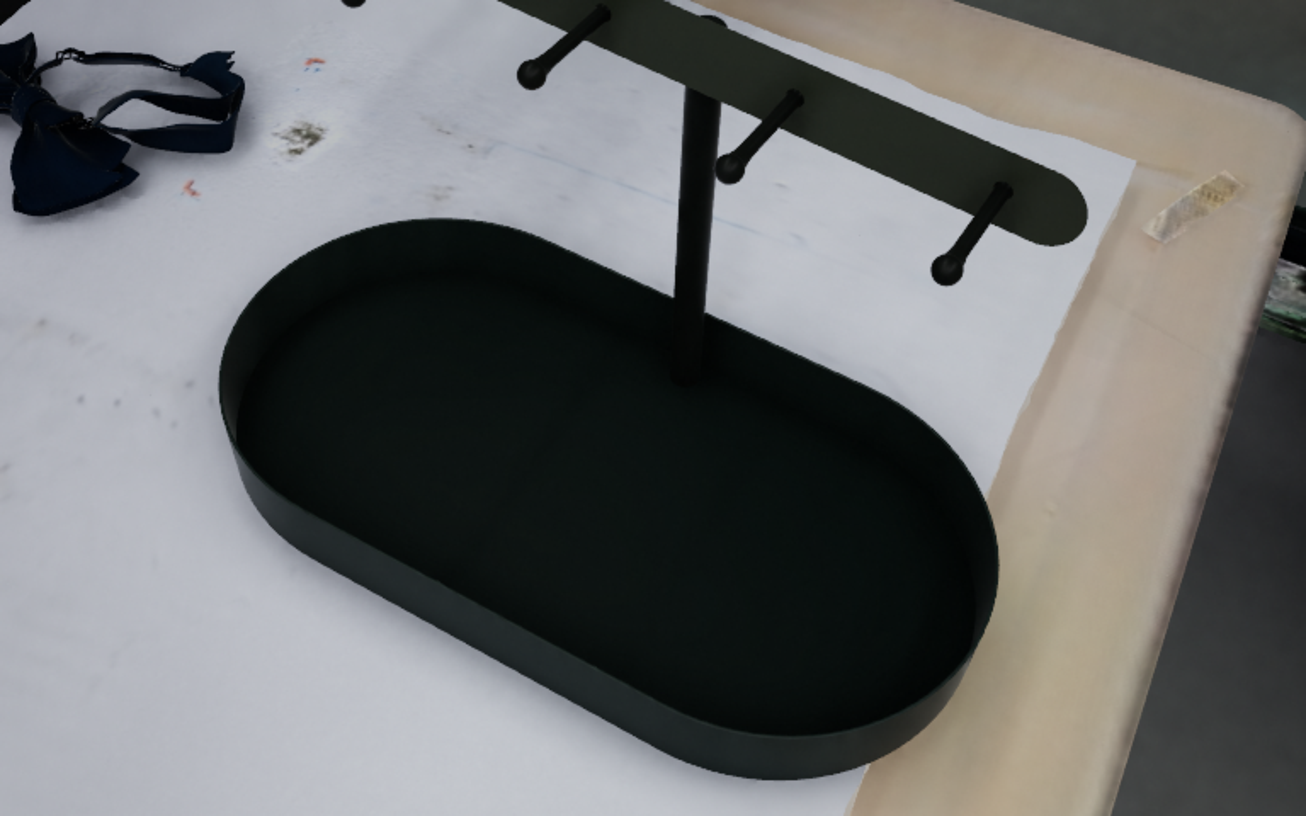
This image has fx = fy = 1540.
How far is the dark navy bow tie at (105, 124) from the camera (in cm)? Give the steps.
True size: about 9.2 cm
Endpoints: (17, 124), (236, 124)
Size in the image = 236 - 17 = 219 px
Depth = focal length * true size / size in the image = 1540 * 9.2 / 219 = 64.7 cm
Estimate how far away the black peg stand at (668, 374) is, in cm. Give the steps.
True size: about 27.3 cm
Endpoints: (353, 231), (992, 522)
Size in the image = sqrt((992 - 353)^2 + (522 - 231)^2) = 702 px
Depth = focal length * true size / size in the image = 1540 * 27.3 / 702 = 59.9 cm
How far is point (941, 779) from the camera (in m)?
0.534
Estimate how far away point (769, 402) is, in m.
0.603
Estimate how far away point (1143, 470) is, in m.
0.623
